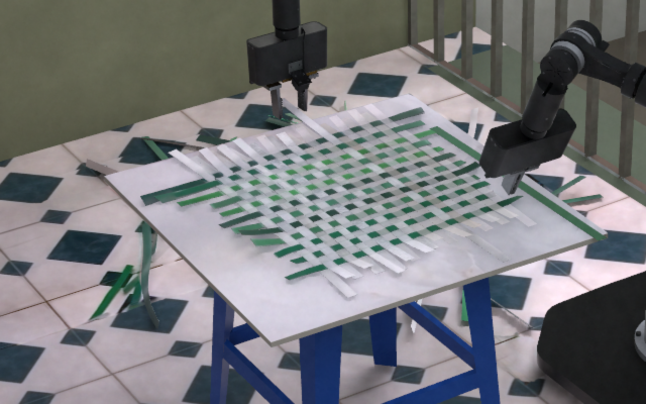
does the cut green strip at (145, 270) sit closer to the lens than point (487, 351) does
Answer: No
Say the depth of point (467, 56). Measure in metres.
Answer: Approx. 4.61 m
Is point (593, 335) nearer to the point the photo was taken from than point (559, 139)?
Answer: No
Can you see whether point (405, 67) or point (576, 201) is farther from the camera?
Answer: Point (405, 67)
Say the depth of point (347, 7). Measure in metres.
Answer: Approx. 4.69 m
